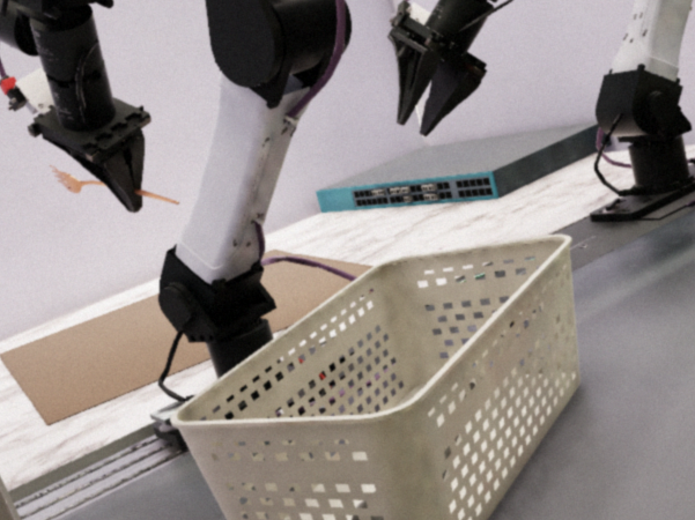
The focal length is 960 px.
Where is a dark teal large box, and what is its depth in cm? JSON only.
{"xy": [483, 162], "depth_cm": 154.7}
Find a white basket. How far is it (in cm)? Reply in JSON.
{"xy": [408, 458], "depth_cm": 50.3}
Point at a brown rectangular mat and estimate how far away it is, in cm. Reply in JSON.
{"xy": [54, 379], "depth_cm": 121.2}
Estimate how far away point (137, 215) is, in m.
1.69
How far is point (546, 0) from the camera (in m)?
1.60
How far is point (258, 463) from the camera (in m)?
0.55
